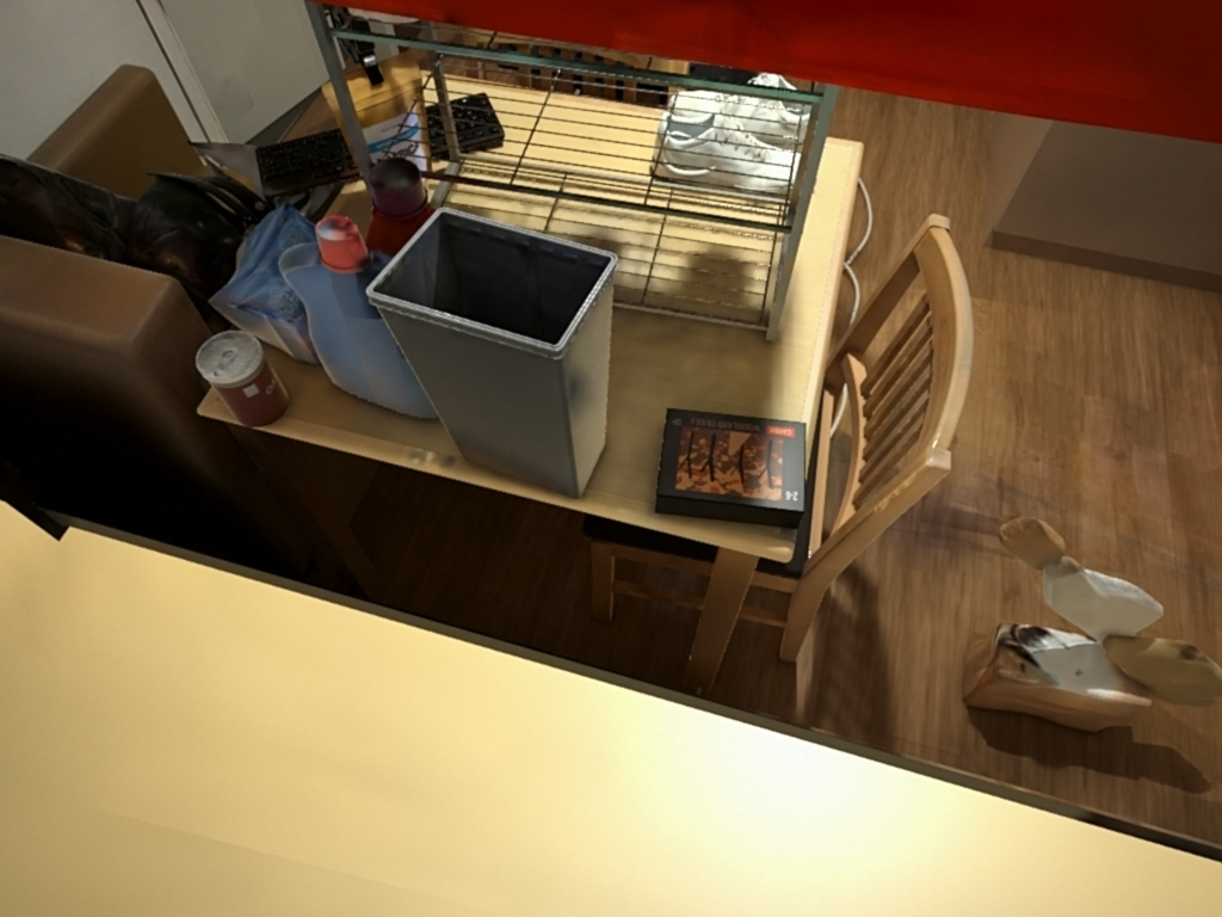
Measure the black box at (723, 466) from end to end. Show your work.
Real size ~ 19.5 cm
Edge pixels: (660, 460), (805, 476)
Size in the image = sqrt((805 - 660)**2 + (476 - 460)**2) = 146 px
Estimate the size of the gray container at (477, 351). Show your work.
Real size ~ 27.3 cm
Edge pixels: (383, 318), (607, 379)
Size in the image = sqrt((607 - 383)**2 + (379 - 318)**2) = 232 px
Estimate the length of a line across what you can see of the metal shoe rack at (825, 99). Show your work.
Real size ~ 75.2 cm
Edge pixels: (349, 137), (807, 213)
Size in the image = sqrt((807 - 349)**2 + (213 - 137)**2) = 464 px
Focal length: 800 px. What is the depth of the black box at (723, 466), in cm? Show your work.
Distance from the camera = focal length * real size / size in the image = 800 * 19.5 / 146 = 106.8 cm
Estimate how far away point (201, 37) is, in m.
2.345
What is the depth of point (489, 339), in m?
0.811
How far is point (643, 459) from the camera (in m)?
1.139
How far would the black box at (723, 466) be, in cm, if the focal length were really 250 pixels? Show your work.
Distance from the camera = focal length * real size / size in the image = 250 * 19.5 / 146 = 33.4 cm
